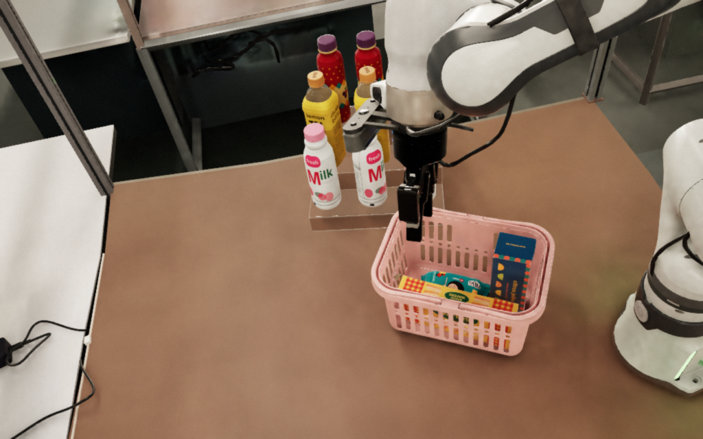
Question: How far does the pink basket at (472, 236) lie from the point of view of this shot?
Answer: approximately 1.10 m

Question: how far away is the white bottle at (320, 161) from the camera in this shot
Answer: approximately 1.18 m

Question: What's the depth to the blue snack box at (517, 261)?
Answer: approximately 0.97 m

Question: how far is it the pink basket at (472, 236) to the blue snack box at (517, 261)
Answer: approximately 0.14 m

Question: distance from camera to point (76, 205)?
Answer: approximately 1.45 m

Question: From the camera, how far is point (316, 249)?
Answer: approximately 1.27 m

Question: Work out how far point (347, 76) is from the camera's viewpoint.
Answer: approximately 2.75 m

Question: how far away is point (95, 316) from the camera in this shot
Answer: approximately 1.21 m

